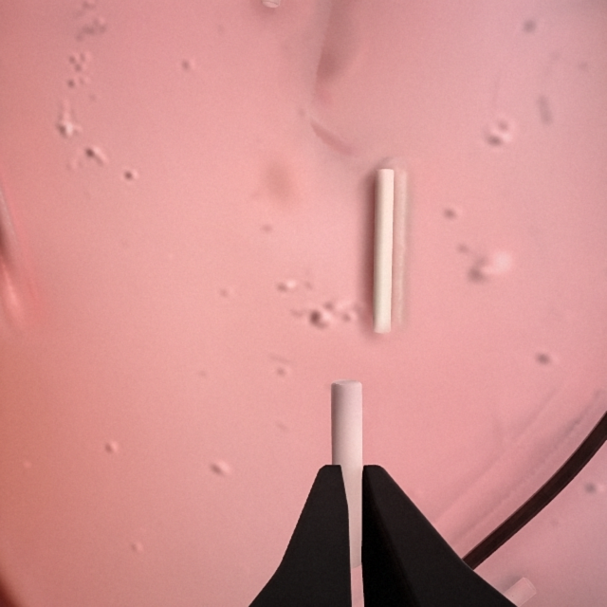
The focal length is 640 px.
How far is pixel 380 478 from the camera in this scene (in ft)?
0.31

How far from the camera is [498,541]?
0.17 metres

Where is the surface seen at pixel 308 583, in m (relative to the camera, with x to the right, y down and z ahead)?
(0.001, 0.029, 0.065)

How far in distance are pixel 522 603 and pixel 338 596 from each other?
5.64 inches

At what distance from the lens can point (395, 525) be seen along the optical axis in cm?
7.8

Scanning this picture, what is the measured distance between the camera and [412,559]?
70mm

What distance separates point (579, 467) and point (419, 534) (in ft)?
0.36

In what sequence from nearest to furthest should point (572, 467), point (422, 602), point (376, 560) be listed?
point (422, 602), point (376, 560), point (572, 467)

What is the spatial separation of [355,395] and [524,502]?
99 mm

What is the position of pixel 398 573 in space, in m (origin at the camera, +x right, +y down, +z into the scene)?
(0.010, 0.029, 0.069)

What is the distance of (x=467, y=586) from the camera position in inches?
2.52

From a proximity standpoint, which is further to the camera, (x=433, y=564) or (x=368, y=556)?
(x=368, y=556)

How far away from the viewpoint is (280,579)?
0.215 feet

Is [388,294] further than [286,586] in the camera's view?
Yes

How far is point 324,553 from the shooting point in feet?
0.23

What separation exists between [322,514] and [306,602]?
0.067 ft

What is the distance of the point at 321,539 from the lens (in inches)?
2.94

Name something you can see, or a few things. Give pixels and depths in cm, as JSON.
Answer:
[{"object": "dark cord", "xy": [531, 510], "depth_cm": 17.1}]
